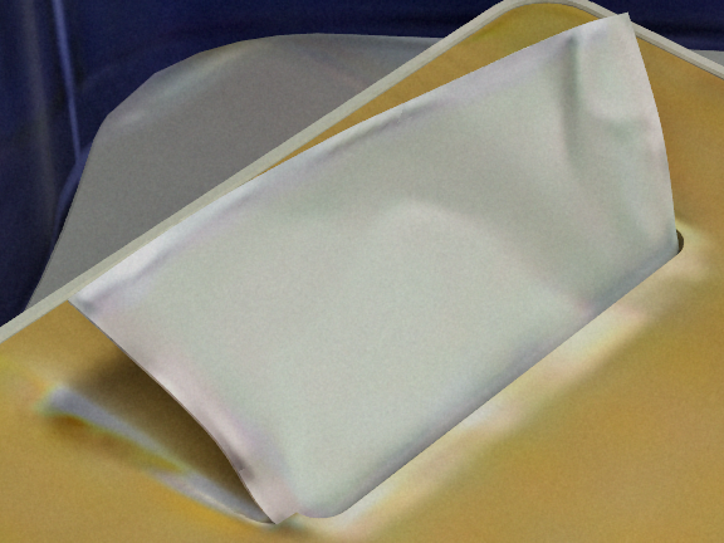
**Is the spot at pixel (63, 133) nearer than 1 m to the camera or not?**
Yep.

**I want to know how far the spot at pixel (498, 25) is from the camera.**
0.470 m.

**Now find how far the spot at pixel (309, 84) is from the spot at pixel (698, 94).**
0.130 m.

